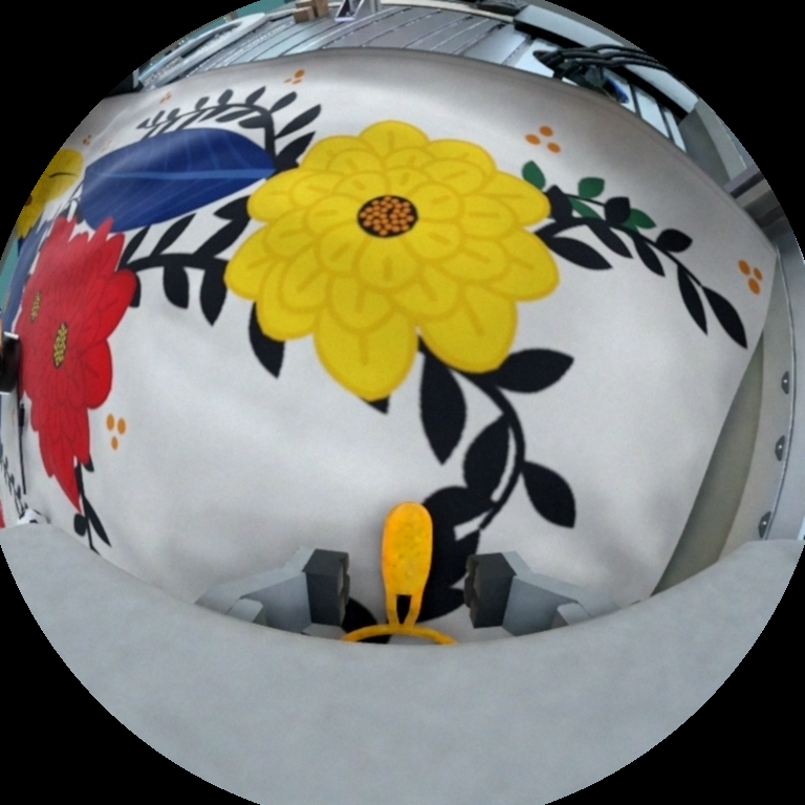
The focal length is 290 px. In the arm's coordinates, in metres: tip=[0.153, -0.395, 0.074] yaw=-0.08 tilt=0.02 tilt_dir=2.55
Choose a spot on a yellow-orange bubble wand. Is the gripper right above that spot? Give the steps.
Yellow-orange bubble wand: pixel (413, 536)
Spot straight below the gripper: (407, 564)
Offset right in the picture ≈ 0.002 m
Offset up in the picture ≈ 0.010 m
Picture right, in the arm's axes = (cos(yaw), sin(yaw)) = (cos(-0.08), sin(-0.08)) = (0.997, -0.080)
Picture up, in the arm's axes = (-sin(yaw), cos(yaw)) = (0.080, 0.997)
Move = offset right × picture right + offset up × picture up = 0.002 × (0.997, -0.080) + 0.010 × (0.080, 0.997) = (0.003, 0.010) m
Target = tip + move = (0.153, -0.395) + (0.003, 0.010) = (0.156, -0.385) m
Length of the move = √(0.003² + 0.010²) = 0.010 m
Lined up (within 0.02 m)? 0.010 < 0.02, so yes
